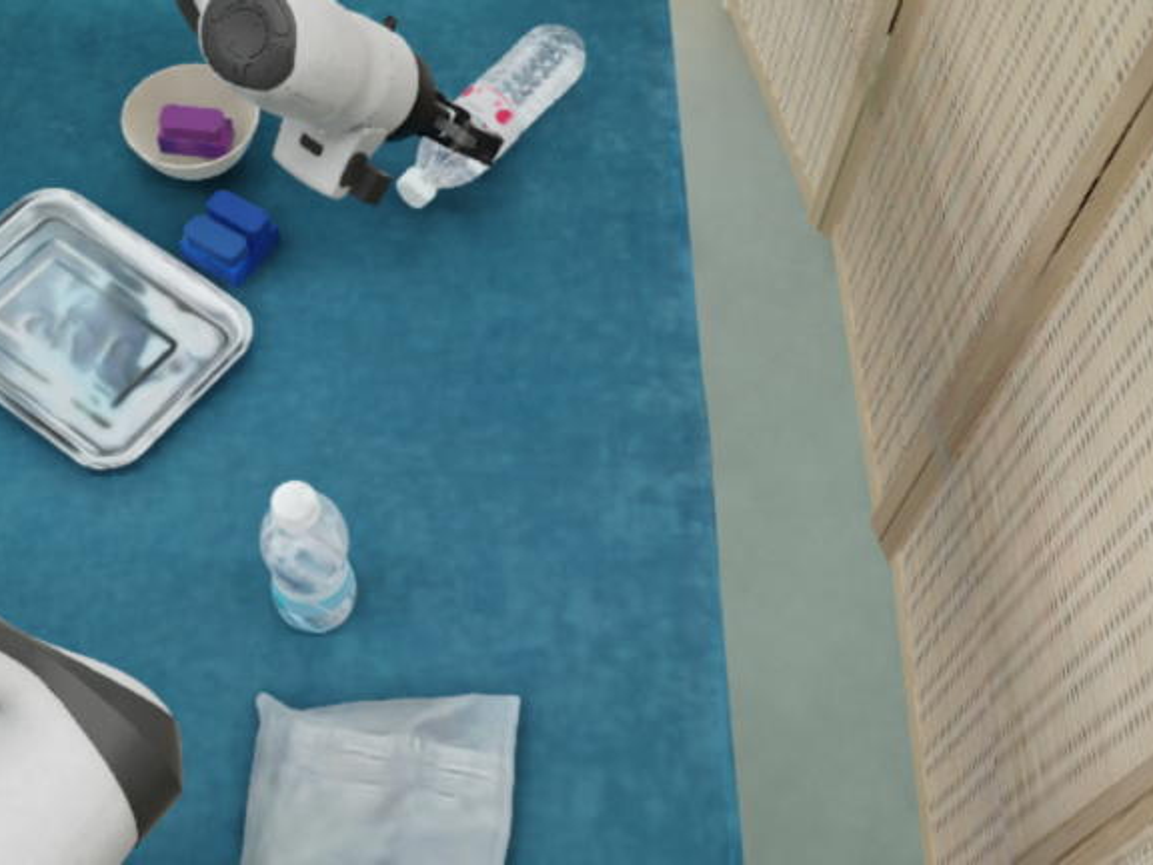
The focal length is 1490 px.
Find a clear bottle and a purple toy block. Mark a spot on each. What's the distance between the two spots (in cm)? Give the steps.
Clear bottle: pixel (505, 107), depth ≈ 131.0 cm
Purple toy block: pixel (219, 137), depth ≈ 130.6 cm
Gap in the image plane ≈ 25.2 cm
Depth gap = 131.0 - 130.6 = 0.4 cm
Straight-line distance = √(gap in the image plane² + depth gap²) = √(25.2² + 0.4²) = 25.2 cm
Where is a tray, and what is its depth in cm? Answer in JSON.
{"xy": [71, 287], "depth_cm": 127.2}
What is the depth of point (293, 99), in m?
1.000
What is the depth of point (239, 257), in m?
1.255
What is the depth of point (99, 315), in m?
1.258
